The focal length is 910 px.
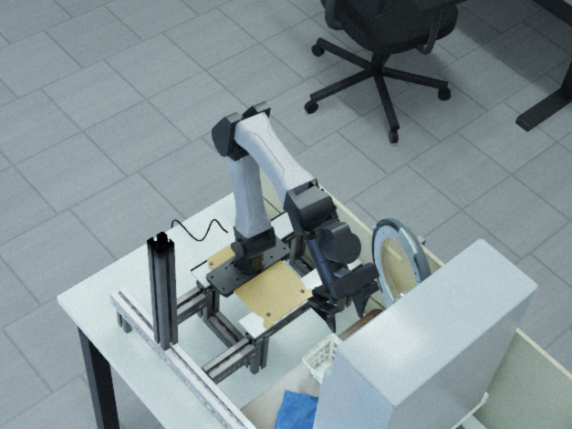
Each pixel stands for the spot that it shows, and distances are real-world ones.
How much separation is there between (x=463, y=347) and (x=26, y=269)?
2.06 meters

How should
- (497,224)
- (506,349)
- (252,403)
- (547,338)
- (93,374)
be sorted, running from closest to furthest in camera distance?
(506,349)
(252,403)
(93,374)
(547,338)
(497,224)

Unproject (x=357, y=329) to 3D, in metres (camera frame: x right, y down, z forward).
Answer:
(0.165, 0.265, 2.098)

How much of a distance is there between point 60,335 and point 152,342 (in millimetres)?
1133

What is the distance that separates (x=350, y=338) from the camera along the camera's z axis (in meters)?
1.52

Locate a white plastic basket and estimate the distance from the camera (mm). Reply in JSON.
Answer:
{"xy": [319, 369], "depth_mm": 2022}

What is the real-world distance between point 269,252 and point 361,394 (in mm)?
631

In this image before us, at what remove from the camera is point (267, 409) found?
1952 mm

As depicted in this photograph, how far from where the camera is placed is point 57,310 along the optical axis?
10.146 ft

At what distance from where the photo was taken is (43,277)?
10.420 ft

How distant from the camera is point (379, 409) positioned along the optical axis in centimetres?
148.8

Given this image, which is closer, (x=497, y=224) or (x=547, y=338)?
(x=547, y=338)

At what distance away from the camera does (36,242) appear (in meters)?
3.27

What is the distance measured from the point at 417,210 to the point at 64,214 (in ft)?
4.34

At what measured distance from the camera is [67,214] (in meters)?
3.36

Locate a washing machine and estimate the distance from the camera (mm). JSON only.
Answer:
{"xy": [453, 318], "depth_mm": 1558}

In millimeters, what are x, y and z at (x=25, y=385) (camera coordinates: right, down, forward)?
(-827, 543, 2907)

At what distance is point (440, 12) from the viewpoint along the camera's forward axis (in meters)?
3.26

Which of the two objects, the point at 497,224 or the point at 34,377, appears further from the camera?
the point at 497,224
